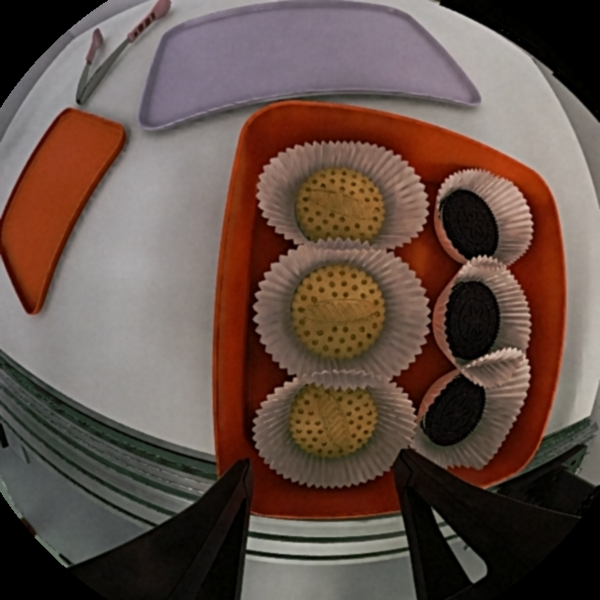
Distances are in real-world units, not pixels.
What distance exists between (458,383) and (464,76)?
289mm

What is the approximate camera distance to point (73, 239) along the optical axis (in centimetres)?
13.6

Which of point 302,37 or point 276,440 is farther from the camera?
point 302,37

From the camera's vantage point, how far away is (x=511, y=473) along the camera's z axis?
0.266ft

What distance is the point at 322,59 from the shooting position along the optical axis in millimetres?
139

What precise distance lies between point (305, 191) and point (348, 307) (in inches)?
2.58

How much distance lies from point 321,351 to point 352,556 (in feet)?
0.65

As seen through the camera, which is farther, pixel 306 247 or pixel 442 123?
pixel 442 123

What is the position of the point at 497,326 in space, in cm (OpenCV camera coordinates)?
(12.8, 1.7, 12.2)

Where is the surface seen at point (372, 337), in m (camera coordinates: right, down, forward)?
(0.037, 0.019, 0.121)

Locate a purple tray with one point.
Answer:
(270, 47)

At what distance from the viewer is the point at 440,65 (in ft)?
0.46

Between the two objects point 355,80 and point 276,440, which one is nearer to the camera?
point 276,440

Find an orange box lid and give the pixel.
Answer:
(32, 224)

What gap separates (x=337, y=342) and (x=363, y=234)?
58mm

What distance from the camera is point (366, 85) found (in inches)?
5.43

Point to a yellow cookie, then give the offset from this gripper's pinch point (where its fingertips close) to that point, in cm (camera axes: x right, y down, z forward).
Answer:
[347, 329], offset (1.4, -5.0, 4.5)

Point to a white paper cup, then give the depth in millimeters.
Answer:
[407,194], 114 millimeters

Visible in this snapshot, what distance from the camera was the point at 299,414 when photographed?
120mm

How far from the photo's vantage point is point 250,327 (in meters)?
0.13

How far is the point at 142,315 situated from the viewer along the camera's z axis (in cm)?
13.5
